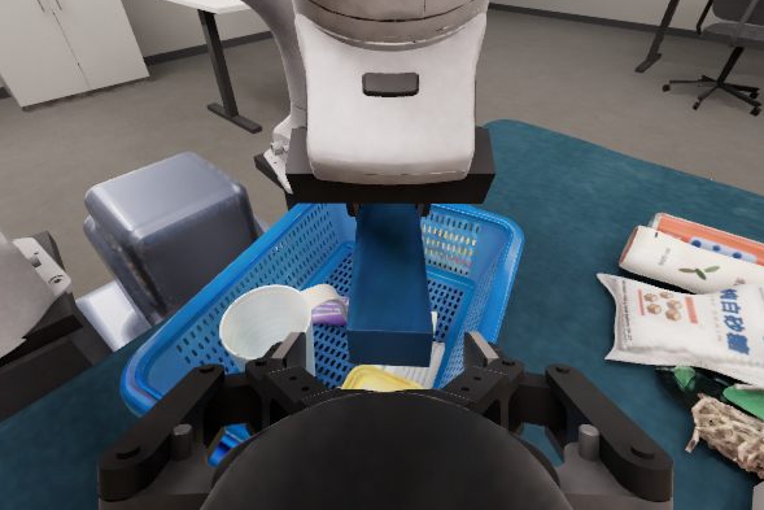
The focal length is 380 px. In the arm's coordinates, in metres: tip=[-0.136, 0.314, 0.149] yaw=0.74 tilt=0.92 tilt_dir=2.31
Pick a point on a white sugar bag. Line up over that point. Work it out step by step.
White sugar bag: pixel (732, 334)
Where the gripper would land: (384, 455)
Offset right in the picture ≈ 0.361 m
Offset up in the picture ≈ 0.123 m
Picture right, in the arm's axes = (cos(yaw), sin(yaw)) = (cos(0.74), sin(0.74)) = (0.738, 0.674)
Picture up, in the arm's axes = (-sin(yaw), cos(yaw)) = (-0.674, 0.738)
Move = offset right · picture right + offset up · picture up = 0.361 · (0.738, 0.674) + 0.123 · (-0.674, 0.738) = (0.184, 0.334) m
New position = tip + move = (-0.136, 0.314) + (0.184, 0.334) = (0.048, 0.648) m
Length of the move = √(0.184² + 0.334²) = 0.381 m
Lined up to begin with (within 0.02 m)? 0.381 ≥ 0.02, so no
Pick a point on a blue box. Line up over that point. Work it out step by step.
Blue box: pixel (393, 267)
Where the gripper would land: (384, 455)
Offset right in the picture ≈ 0.007 m
Offset up in the picture ≈ 0.079 m
Picture right, in the arm's axes = (cos(yaw), sin(yaw)) = (cos(0.74), sin(0.74)) = (0.738, 0.674)
Picture up, in the arm's axes = (-sin(yaw), cos(yaw)) = (-0.674, 0.738)
Move = offset right · picture right + offset up · picture up = 0.007 · (0.738, 0.674) + 0.079 · (-0.674, 0.738) = (-0.048, 0.063) m
New position = tip + move = (-0.136, 0.314) + (-0.048, 0.063) = (-0.184, 0.377) m
Length of the move = √((-0.048)² + 0.063²) = 0.079 m
Lined up to begin with (within 0.02 m)? 0.079 ≥ 0.02, so no
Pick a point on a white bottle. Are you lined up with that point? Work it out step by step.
White bottle: pixel (654, 252)
Where the gripper would land: (384, 455)
Offset right in the picture ≈ 0.340 m
Offset up in the picture ≈ 0.238 m
Picture right, in the arm's axes = (cos(yaw), sin(yaw)) = (cos(0.74), sin(0.74)) = (0.738, 0.674)
Picture up, in the arm's axes = (-sin(yaw), cos(yaw)) = (-0.674, 0.738)
Move = offset right · picture right + offset up · picture up = 0.340 · (0.738, 0.674) + 0.238 · (-0.674, 0.738) = (0.091, 0.405) m
New position = tip + move = (-0.136, 0.314) + (0.091, 0.405) = (-0.045, 0.719) m
Length of the move = √(0.091² + 0.405²) = 0.415 m
Lined up (within 0.02 m)? 0.415 ≥ 0.02, so no
